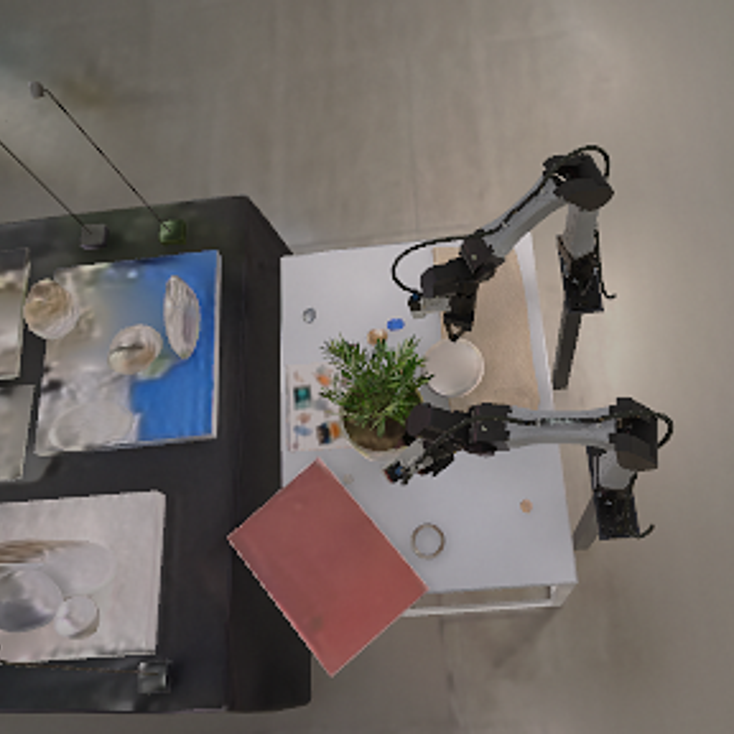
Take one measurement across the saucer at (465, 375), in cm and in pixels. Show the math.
Physical size ≈ 12.8 cm
Endpoints: (452, 341), (452, 396)
Size in the image = 396 − 341 = 55 px
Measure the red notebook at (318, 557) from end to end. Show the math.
Physical size ≈ 37.8 cm
Endpoints: (269, 499), (382, 634)
Size in the image = √((382 − 269)² + (634 − 499)²) = 176 px
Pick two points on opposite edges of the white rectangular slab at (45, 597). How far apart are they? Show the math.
Physical size ≈ 34.4 cm
Endpoints: (39, 500), (49, 659)
Size in the image = √((49 − 39)² + (659 − 500)²) = 159 px
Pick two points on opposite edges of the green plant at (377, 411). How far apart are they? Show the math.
Physical size ≈ 23.8 cm
Endpoints: (377, 344), (377, 461)
Size in the image = 461 − 344 = 117 px
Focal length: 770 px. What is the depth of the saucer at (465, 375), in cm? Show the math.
Depth = focal length × physical size ÷ size in the image = 770 × 12.8 ÷ 55 = 179.2 cm
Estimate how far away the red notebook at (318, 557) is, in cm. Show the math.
Depth = focal length × physical size ÷ size in the image = 770 × 37.8 ÷ 176 = 165.4 cm
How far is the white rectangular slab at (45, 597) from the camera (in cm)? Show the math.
Depth = focal length × physical size ÷ size in the image = 770 × 34.4 ÷ 159 = 166.6 cm
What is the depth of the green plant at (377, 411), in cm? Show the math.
Depth = focal length × physical size ÷ size in the image = 770 × 23.8 ÷ 117 = 156.6 cm
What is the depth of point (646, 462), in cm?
124.5
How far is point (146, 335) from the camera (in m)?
1.809
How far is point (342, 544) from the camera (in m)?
1.640
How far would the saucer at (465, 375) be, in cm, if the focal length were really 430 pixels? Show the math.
Depth = focal length × physical size ÷ size in the image = 430 × 12.8 ÷ 55 = 100.1 cm
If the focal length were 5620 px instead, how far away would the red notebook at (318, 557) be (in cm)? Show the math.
Depth = focal length × physical size ÷ size in the image = 5620 × 37.8 ÷ 176 = 1207.0 cm
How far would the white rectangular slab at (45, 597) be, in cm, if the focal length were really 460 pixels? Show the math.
Depth = focal length × physical size ÷ size in the image = 460 × 34.4 ÷ 159 = 99.5 cm
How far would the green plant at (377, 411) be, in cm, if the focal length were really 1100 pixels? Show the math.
Depth = focal length × physical size ÷ size in the image = 1100 × 23.8 ÷ 117 = 223.8 cm
